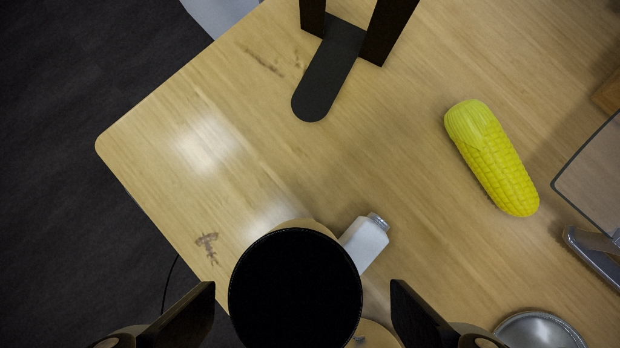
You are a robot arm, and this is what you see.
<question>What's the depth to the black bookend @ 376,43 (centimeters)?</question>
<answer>Roughly 22.2 cm.</answer>
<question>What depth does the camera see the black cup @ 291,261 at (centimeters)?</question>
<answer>Somewhere near 21.8 cm.</answer>
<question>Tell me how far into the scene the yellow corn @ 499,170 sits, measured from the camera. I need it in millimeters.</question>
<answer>Somewhere near 206 mm.</answer>
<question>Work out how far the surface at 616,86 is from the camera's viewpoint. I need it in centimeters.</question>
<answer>I'd say 23.0 cm.</answer>
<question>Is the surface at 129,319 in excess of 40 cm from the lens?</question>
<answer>yes</answer>
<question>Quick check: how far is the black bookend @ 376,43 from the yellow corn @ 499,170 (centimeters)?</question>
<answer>That's roughly 19.2 cm.</answer>
